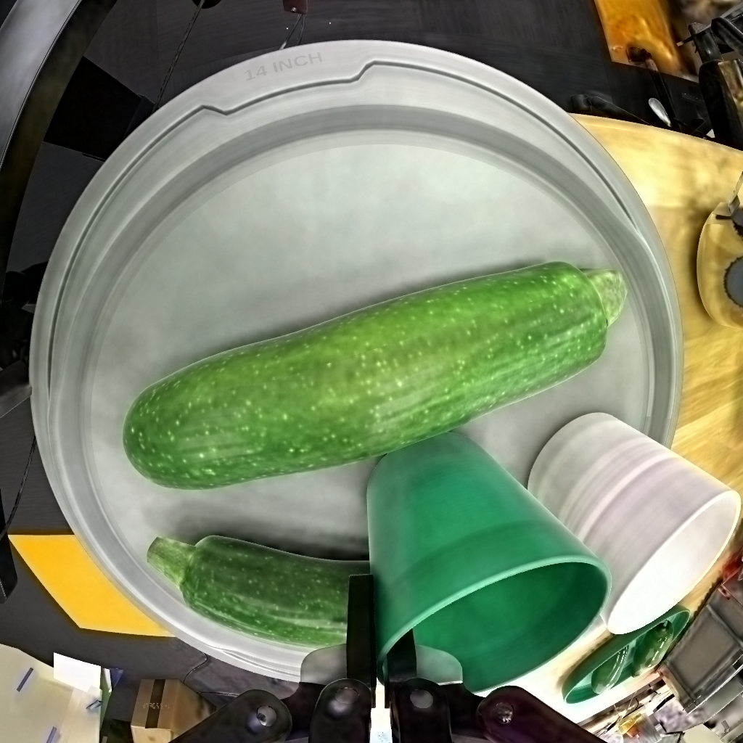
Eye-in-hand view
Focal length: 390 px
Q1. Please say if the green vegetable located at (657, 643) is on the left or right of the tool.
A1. Right.

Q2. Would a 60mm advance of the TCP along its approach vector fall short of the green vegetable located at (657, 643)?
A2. Yes.

